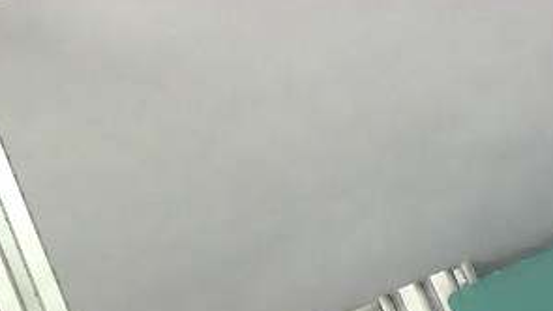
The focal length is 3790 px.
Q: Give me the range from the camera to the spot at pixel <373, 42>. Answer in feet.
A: The distance between the camera and the spot at pixel <373, 42> comes out to 9.3 ft.
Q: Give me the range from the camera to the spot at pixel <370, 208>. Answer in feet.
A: The distance between the camera and the spot at pixel <370, 208> comes out to 10.3 ft.
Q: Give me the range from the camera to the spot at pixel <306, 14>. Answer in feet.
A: The distance between the camera and the spot at pixel <306, 14> comes out to 8.9 ft.
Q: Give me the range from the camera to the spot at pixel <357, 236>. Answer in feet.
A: The distance between the camera and the spot at pixel <357, 236> comes out to 10.5 ft.
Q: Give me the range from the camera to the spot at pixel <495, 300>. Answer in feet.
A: The distance between the camera and the spot at pixel <495, 300> comes out to 11.0 ft.
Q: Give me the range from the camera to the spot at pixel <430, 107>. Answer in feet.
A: The distance between the camera and the spot at pixel <430, 107> comes out to 9.8 ft.
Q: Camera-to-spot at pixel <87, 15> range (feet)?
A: From the look of it, the spot at pixel <87, 15> is 8.5 ft from the camera.
